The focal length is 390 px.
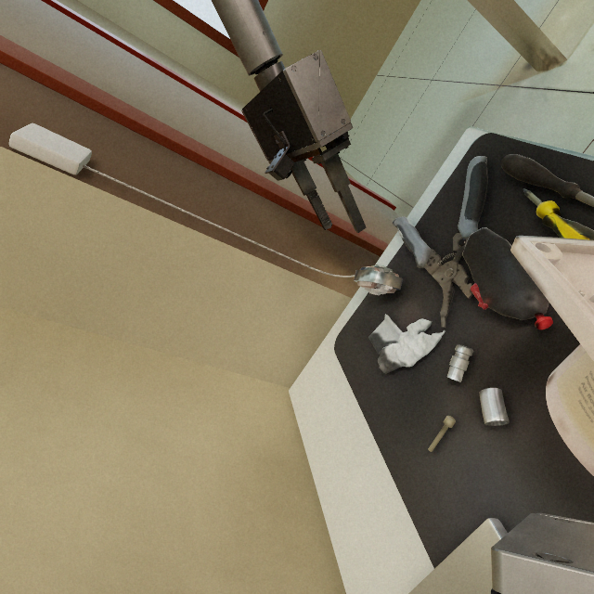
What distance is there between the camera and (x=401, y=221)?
0.530 m

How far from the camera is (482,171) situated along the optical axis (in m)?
0.437

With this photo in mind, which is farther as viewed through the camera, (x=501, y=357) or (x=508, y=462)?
(x=501, y=357)

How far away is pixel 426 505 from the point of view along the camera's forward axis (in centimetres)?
36.8

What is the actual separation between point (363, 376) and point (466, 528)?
0.211 meters

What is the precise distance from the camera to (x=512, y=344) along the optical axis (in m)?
0.349

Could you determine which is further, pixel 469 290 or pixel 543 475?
pixel 469 290

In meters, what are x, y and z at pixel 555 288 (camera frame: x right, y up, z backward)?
(0.122, 0.004, -0.183)

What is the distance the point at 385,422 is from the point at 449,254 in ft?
0.674

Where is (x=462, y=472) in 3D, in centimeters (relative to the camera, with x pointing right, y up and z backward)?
(14.8, -15.7, -34.8)

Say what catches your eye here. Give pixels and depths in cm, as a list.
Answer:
- grey handled wire stripper (476, 189): 43.1 cm
- black handled screwdriver (527, 169): 37.5 cm
- crumpled white tissue (389, 359): 45.9 cm
- silver metal cylinder (495, 397): 32.9 cm

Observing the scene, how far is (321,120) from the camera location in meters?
0.381

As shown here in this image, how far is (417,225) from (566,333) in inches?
9.85

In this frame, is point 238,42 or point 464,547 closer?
point 464,547

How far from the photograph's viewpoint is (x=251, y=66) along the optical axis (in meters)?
0.413

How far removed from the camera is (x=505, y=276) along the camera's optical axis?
34.6cm

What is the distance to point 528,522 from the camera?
9.7 centimetres

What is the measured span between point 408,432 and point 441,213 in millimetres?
268
